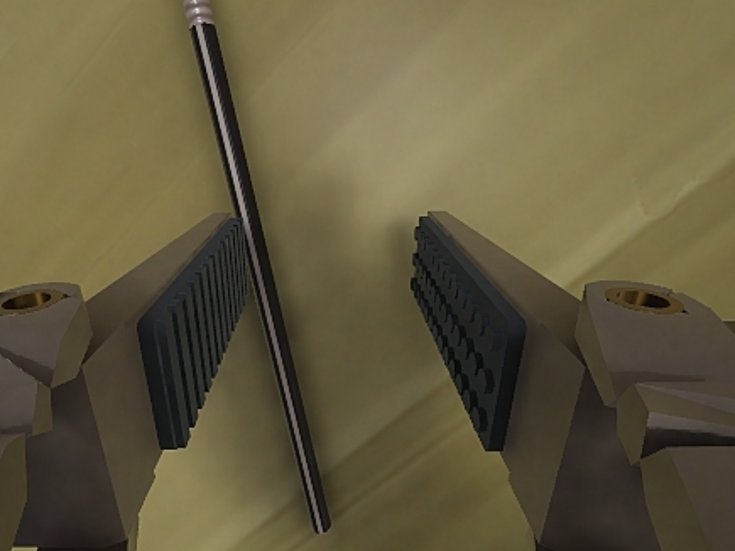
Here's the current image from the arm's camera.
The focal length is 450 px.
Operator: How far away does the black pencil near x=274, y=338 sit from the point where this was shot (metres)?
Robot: 0.143 m
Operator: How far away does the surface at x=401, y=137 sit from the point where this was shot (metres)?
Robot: 0.138 m
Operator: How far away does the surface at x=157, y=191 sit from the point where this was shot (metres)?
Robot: 0.139 m
